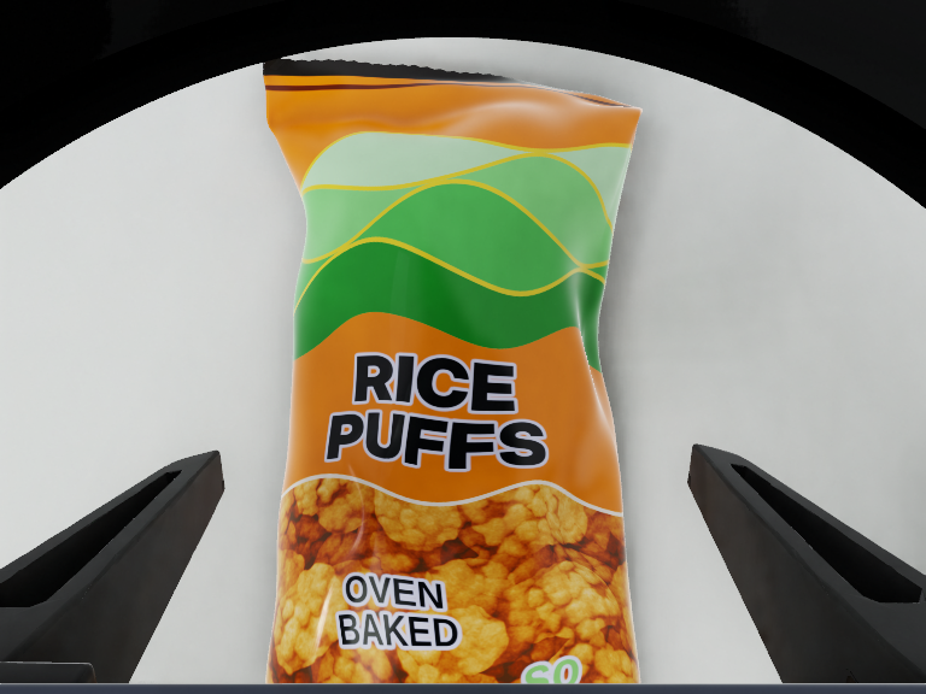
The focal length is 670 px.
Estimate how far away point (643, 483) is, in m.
0.187
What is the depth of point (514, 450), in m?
0.145
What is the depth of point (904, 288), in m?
0.198
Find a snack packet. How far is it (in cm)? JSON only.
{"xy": [492, 386], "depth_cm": 14.7}
